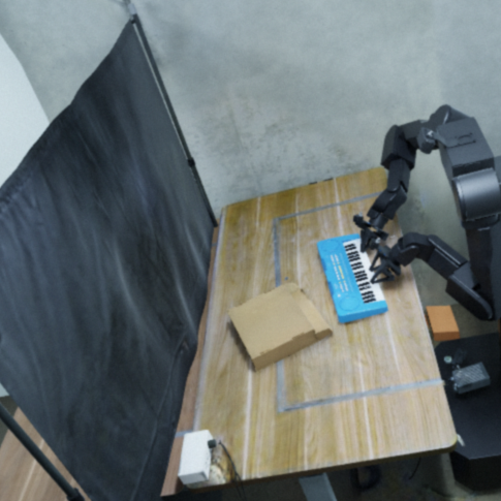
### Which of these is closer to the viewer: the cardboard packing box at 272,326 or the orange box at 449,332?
The cardboard packing box.

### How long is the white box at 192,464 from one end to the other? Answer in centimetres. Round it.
15 centimeters.

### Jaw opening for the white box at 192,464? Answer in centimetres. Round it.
8 centimeters.

